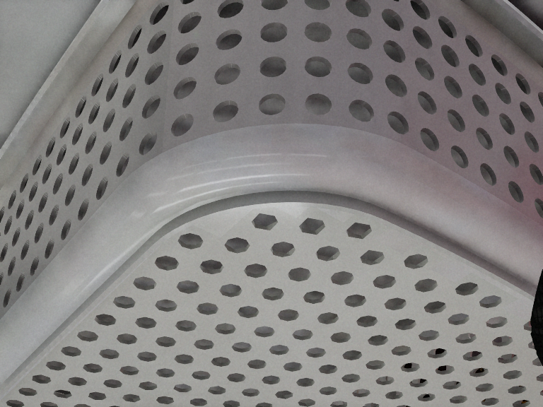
Compute the depth of the white perforated basket at pixel (160, 201) in camera coordinates. Reply in plain English. Answer: The camera is 15.9 cm from the white perforated basket at pixel (160, 201).
Compute the depth of point (203, 168) in camera coordinates. Reply in plain English. Answer: The camera is 15.3 cm from point (203, 168).
Compute the depth of point (314, 145) in camera coordinates. Reply in plain English. Answer: The camera is 15.0 cm from point (314, 145).
Compute the depth of point (235, 136) in camera coordinates. Reply in plain English. Answer: The camera is 15.2 cm from point (235, 136).
Compute the depth of point (536, 298) in camera coordinates. Reply in plain English. Answer: The camera is 9.4 cm from point (536, 298).
Compute the depth of point (367, 393) in camera coordinates. Reply in plain English. Answer: The camera is 23.6 cm from point (367, 393).
Tell which is farther away: point (531, 343) or point (39, 1). Reply in plain English. Answer: That would be point (531, 343).
